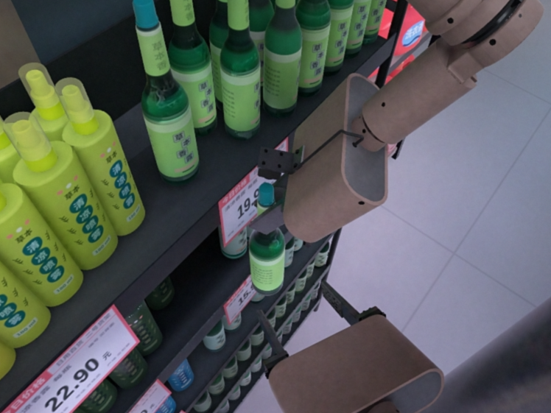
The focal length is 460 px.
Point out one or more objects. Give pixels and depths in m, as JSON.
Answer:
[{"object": "green glass bottle", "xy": [272, 271], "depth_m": 0.635}, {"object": "price tag", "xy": [114, 338], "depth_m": 0.525}]

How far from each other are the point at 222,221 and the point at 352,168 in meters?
0.250

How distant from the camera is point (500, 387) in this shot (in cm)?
47.2

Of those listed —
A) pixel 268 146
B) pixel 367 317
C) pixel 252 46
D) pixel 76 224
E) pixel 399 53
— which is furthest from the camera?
pixel 399 53

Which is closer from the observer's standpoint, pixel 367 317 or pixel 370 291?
pixel 367 317

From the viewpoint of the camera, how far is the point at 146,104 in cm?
49.5

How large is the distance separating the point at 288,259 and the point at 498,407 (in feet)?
2.256

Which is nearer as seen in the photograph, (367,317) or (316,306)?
(367,317)

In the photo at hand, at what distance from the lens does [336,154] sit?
0.402 meters

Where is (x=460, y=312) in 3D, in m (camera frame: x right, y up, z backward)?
(0.756, -0.435, -1.857)

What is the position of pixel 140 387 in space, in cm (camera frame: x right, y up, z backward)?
(-21.1, -28.4, -74.3)

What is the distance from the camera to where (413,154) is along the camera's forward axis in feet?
7.615

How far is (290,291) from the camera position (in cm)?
134.0

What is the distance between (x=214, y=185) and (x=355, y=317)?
244 millimetres

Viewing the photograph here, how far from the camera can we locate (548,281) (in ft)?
6.384

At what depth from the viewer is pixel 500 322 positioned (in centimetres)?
183.9

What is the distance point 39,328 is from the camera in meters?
0.487

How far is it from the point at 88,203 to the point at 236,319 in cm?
62.1
